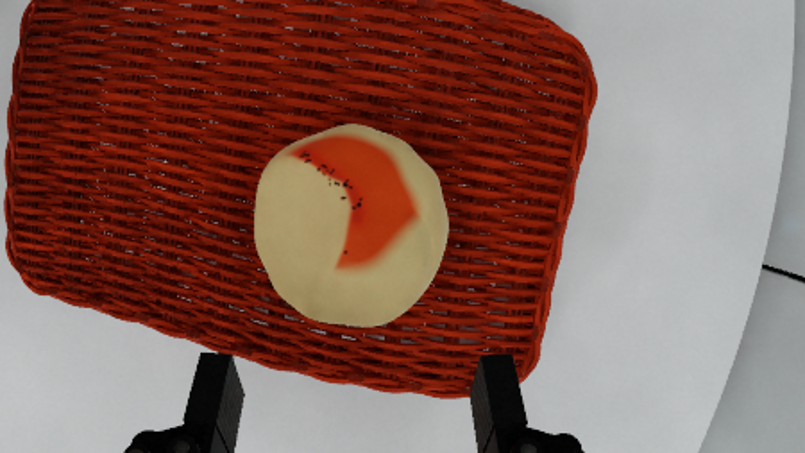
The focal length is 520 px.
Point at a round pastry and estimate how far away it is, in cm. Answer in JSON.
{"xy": [371, 201], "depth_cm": 12.9}
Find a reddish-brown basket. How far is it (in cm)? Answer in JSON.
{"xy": [42, 68], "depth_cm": 17.4}
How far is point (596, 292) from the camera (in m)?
0.280
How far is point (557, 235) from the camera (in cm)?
18.0
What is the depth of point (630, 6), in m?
0.262
